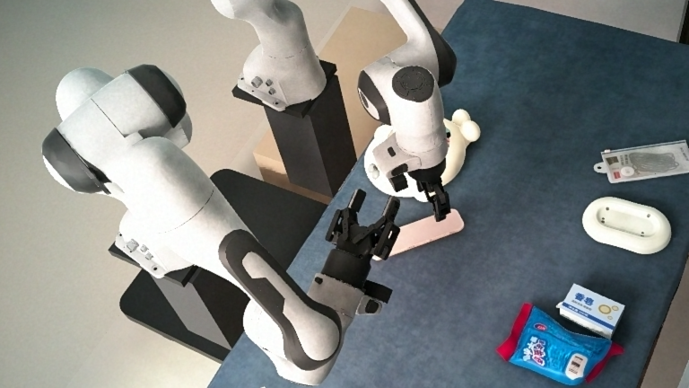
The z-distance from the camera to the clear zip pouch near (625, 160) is 1.72 m.
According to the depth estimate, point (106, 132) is 1.13 m from the camera.
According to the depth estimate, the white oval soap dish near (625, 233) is 1.60 m from the camera.
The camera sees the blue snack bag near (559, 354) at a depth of 1.46 m.
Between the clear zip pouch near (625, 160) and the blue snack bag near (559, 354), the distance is 0.49 m.
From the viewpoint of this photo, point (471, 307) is 1.58 m away.
